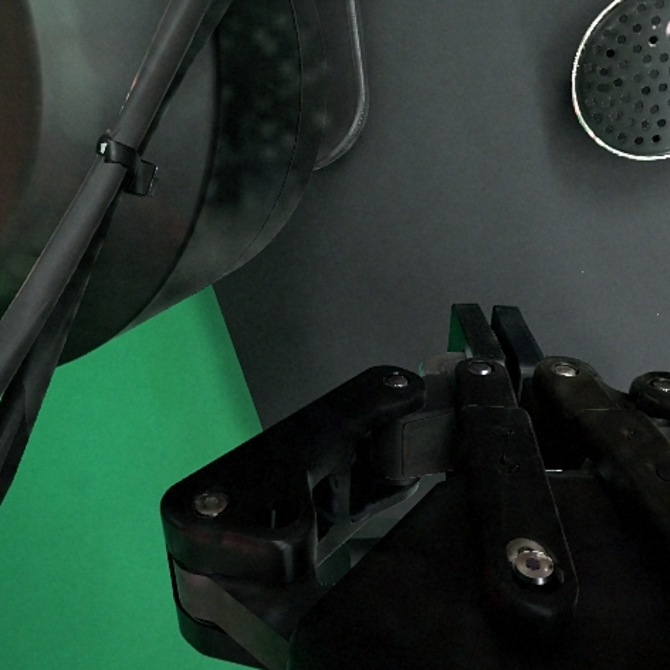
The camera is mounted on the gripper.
(1) In the gripper's frame, what is the left/right and up/down move toward point column 386, row 156?
Solution: 0.8 inches left, then 0.5 inches up.
(2) Compute the x-y correction (tool frame, no approach) needed to point the gripper at point column 330, row 567.
Solution: 1.9 inches left, then 4.7 inches down.
(3) how far r the fingers from point column 317, row 233
Solution: 10.6 inches.
(4) what's the forward distance to point column 330, row 567 from the fingertips along the tool axis
Solution: 1.1 inches.
